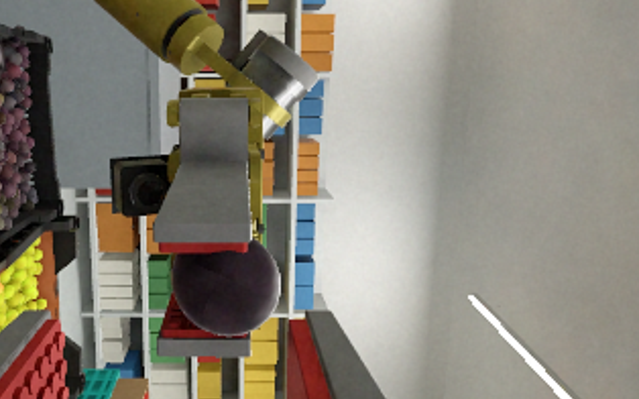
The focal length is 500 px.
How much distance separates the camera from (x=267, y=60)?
0.429 m

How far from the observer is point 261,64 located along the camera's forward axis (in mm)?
430

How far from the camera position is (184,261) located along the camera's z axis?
4.68 inches

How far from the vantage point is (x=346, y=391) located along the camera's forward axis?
67mm

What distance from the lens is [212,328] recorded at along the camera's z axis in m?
0.118

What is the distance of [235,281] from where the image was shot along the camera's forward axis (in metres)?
0.115

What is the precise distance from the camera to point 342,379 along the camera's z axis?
69 millimetres

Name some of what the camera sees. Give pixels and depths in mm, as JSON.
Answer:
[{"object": "loose grape", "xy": [226, 296], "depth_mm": 114}]

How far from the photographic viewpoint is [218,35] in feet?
1.549
